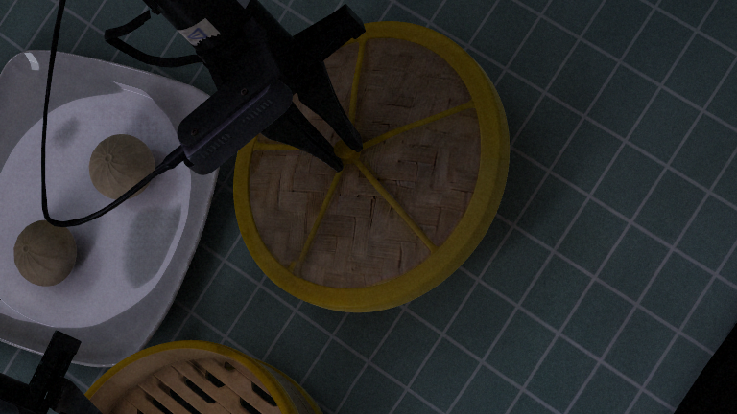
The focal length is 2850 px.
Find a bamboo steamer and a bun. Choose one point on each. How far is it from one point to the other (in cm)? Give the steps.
Bamboo steamer: pixel (161, 362), depth ≈ 214.6 cm
Bun: pixel (51, 256), depth ≈ 221.6 cm
Gap in the image plane ≈ 12.0 cm
Depth gap = 221.6 - 214.6 = 7.0 cm
Total distance = √(gap in the image plane² + depth gap²) = √(12.0² + 7.0²) = 13.9 cm
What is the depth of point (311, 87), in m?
2.01
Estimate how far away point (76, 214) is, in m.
2.26
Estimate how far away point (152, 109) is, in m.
2.25
